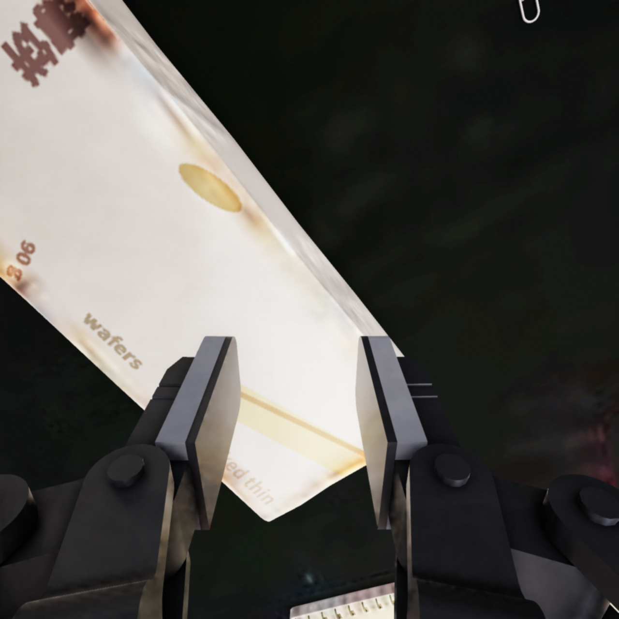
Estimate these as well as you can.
**Question:** Looking at this photo, what's the depth of the spot at pixel (269, 234)?
[1] 0.097 metres
[2] 0.067 metres
[3] 0.140 metres
[4] 0.046 metres
**Answer:** 3

**Question:** Is the spot at pixel (180, 567) in front of the spot at pixel (138, 197), as seen from the camera?
[1] No
[2] Yes
**Answer:** 2

**Question:** quick q: the spot at pixel (78, 332) farther from cam than the spot at pixel (56, 17)?
[1] No
[2] Yes
**Answer:** 2

**Question:** In this picture, how far from the camera is the spot at pixel (111, 200)?
[1] 0.226 metres
[2] 0.137 metres
[3] 0.083 metres
[4] 0.050 metres
**Answer:** 2

